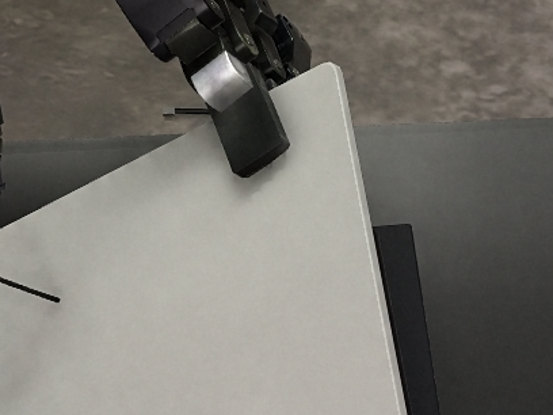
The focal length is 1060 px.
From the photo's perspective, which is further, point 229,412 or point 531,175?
point 531,175

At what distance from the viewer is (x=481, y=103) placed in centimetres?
168.4

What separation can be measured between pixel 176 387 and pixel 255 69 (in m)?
0.114

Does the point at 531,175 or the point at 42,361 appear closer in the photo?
the point at 42,361

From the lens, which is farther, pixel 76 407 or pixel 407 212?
pixel 407 212

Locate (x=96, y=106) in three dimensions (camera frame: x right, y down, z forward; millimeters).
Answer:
(-283, -159, 1667)

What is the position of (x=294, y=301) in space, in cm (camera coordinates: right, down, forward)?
(0.6, 3.0, 34.3)

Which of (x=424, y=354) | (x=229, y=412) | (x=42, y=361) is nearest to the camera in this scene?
(x=229, y=412)

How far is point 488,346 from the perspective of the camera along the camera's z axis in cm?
60.8

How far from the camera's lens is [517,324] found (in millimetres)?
614

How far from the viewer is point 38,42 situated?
5.627 ft

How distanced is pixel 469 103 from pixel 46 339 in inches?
53.17

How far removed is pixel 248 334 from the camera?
35.1 cm

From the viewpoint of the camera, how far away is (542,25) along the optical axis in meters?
1.751

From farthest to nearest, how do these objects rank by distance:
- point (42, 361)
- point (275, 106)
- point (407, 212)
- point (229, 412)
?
point (407, 212)
point (42, 361)
point (275, 106)
point (229, 412)

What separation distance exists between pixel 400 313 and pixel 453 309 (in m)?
0.108

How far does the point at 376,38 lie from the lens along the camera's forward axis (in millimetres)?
1732

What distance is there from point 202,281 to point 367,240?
0.222ft

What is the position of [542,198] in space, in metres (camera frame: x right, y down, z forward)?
(0.162, -0.005, 0.647)

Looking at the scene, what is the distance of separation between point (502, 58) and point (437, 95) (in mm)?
130

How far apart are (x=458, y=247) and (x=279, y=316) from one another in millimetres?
308

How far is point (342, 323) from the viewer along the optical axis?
33.0 centimetres

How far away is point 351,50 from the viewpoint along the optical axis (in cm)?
172.1
